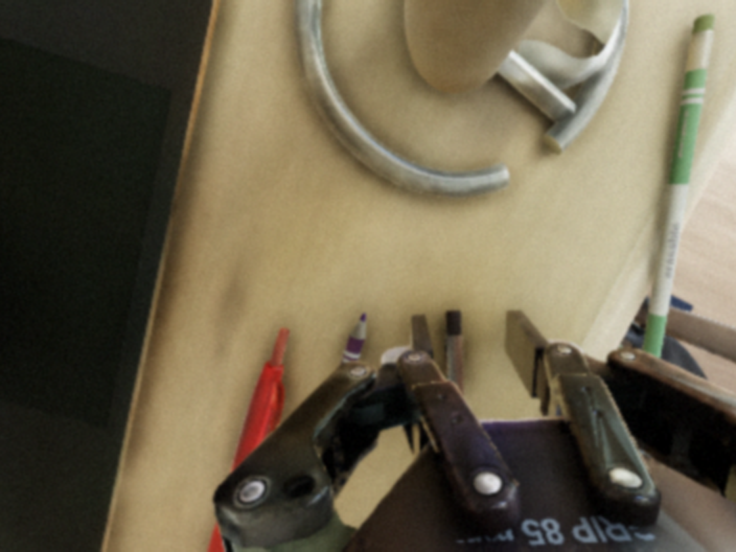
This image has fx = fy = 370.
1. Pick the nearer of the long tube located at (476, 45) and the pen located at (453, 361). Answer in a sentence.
When the long tube located at (476, 45) and the pen located at (453, 361) are compared by distance to the camera, the closer is the long tube.
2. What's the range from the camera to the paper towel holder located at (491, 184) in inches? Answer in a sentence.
The z-distance from the camera to the paper towel holder located at (491, 184) is 6.1 inches.
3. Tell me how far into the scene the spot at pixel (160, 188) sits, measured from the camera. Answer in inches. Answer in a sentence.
The scene depth at the spot at pixel (160, 188) is 6.4 inches.
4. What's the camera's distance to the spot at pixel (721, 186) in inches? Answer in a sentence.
The spot at pixel (721, 186) sits 33.8 inches from the camera.
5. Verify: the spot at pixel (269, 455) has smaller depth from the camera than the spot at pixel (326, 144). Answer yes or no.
yes
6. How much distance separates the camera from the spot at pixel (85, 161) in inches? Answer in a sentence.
The spot at pixel (85, 161) has a depth from the camera of 6.4 inches.
